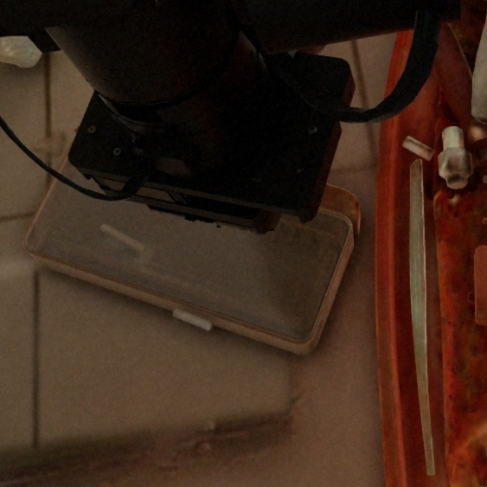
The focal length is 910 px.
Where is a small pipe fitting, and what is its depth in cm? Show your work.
Position in the image: (451, 165)
Edges: (451, 126), (458, 188)
Span in the image = √((458 - 451)² + (188 - 126)²) = 62 px
Real span ≈ 3.6 cm
Distance = focal length · real span / span in the image = 910 · 3.6 / 62 = 52.8 cm
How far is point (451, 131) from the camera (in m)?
0.52
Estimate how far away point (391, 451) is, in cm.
45.1
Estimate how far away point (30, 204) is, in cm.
56.4
